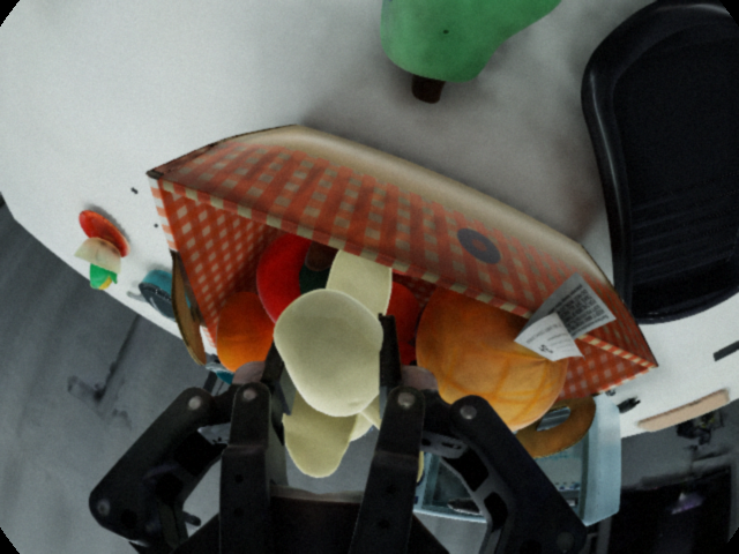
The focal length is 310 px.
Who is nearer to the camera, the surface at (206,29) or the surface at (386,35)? the surface at (386,35)
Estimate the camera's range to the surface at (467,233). around 12 cm
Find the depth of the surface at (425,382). around 10 cm
